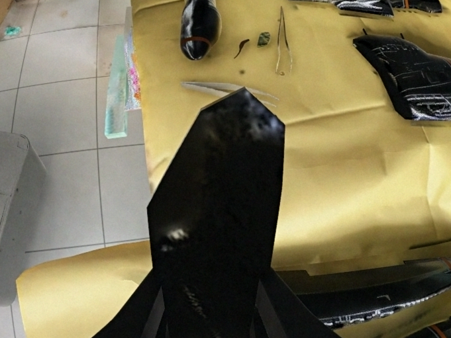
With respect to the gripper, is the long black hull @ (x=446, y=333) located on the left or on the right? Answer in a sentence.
In the photo, the long black hull @ (x=446, y=333) is found to the right of the gripper.
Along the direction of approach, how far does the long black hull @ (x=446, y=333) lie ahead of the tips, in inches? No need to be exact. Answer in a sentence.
The remaining forward travel before the fingers are even with the long black hull @ (x=446, y=333) is 2in.
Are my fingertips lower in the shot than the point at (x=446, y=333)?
No.
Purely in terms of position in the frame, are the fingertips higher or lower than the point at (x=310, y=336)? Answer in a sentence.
In the frame, the fingertips appear higher than the point at (x=310, y=336).
